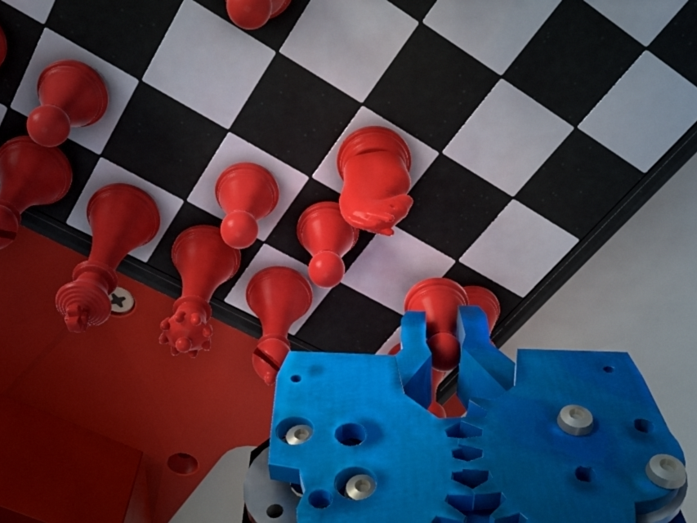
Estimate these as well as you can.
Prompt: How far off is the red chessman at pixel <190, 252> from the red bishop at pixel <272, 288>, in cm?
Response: Approx. 2.2 cm

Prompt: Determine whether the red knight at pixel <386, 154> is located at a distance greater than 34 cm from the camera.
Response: No

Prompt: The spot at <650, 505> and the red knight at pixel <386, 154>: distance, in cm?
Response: Approx. 9.3 cm

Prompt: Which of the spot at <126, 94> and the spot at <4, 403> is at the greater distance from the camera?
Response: The spot at <4, 403>

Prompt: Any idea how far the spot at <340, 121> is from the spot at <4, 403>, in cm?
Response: Approx. 13.5 cm

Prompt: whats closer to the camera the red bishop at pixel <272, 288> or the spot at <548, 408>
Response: The spot at <548, 408>

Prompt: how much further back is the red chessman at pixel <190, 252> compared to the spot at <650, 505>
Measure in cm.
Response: Approx. 8.1 cm

